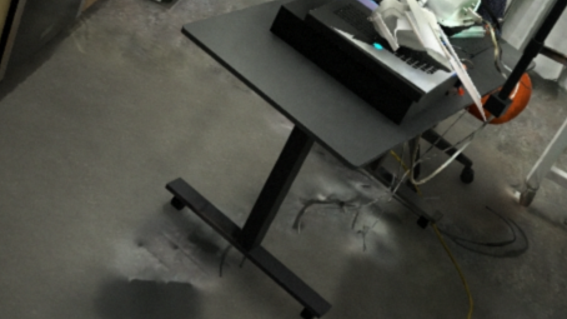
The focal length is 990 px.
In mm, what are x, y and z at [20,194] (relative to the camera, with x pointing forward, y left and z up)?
(2969, 775, -103)

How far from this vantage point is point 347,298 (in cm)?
318.7

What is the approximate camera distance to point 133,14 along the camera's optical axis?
401.0cm

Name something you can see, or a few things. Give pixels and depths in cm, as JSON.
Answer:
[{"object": "oven door", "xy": [54, 3], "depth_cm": 318.5}, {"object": "laptop stand", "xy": [399, 104], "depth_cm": 258.1}, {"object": "white vr headset", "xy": [425, 29], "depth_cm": 258.5}]

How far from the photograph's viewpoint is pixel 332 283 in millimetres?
3215

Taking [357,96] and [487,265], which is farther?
[487,265]

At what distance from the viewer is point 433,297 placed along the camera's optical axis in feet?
11.046

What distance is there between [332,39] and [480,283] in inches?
52.04

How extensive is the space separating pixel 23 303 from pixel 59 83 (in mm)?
1033

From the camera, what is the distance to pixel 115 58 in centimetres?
371.9

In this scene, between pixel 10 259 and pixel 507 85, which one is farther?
pixel 507 85

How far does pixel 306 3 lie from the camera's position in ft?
9.005

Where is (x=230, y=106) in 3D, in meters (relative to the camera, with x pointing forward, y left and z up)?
(3.772, 0.201, 0.199)

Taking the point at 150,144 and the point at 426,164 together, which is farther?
the point at 426,164

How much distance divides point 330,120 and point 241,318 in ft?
2.468

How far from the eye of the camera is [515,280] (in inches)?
142.95

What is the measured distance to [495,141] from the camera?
440.2cm

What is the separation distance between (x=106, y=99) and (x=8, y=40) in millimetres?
595
